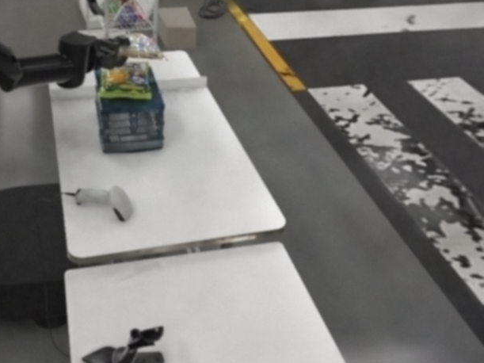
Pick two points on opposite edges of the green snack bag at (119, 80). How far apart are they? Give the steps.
Actual size: about 14.9 cm
Endpoints: (101, 80), (147, 80)
Apparent size = 147 - 101 = 46 px
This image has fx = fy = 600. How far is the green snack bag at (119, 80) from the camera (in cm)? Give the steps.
Depth = focal length * actual size / apparent size = 600 * 14.9 / 46 = 194.3 cm
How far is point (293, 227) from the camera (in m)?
2.796
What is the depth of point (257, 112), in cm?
371.0
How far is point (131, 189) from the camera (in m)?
1.786
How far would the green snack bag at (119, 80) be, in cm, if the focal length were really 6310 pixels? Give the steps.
Depth = focal length * actual size / apparent size = 6310 * 14.9 / 46 = 2043.9 cm
